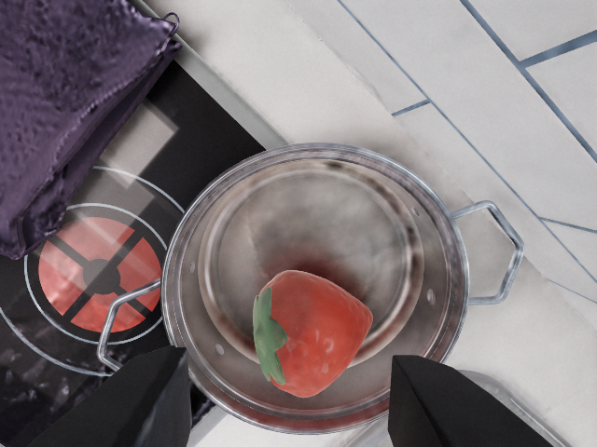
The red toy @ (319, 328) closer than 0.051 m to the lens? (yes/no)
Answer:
no
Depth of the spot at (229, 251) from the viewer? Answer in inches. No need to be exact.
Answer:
5 in
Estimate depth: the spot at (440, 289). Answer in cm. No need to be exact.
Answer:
12 cm
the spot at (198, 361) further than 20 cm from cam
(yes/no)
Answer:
no
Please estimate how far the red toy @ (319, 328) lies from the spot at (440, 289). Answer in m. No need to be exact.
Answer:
0.05 m
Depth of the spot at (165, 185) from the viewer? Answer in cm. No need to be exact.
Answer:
13 cm
